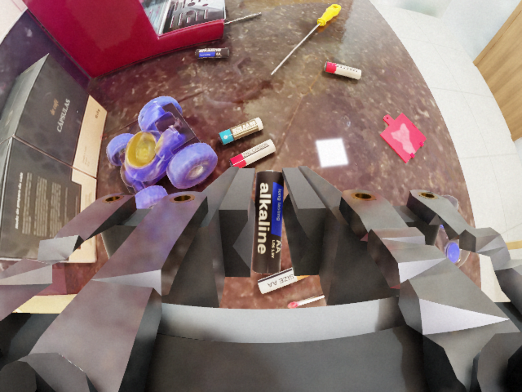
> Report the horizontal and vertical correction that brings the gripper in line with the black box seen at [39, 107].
left 23.6 cm, then up 7.4 cm
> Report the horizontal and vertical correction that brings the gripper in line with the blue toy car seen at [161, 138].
left 9.2 cm, then up 2.2 cm
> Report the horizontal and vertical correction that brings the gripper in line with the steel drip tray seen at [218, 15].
left 6.9 cm, then up 20.6 cm
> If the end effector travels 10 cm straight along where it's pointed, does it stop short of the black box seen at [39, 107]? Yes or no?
no
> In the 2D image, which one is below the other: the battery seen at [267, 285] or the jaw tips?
the battery seen at [267, 285]
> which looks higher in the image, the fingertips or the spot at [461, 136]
the spot at [461, 136]
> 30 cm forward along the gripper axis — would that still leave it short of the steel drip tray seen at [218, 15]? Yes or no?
no
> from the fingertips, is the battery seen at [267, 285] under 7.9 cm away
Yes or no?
no
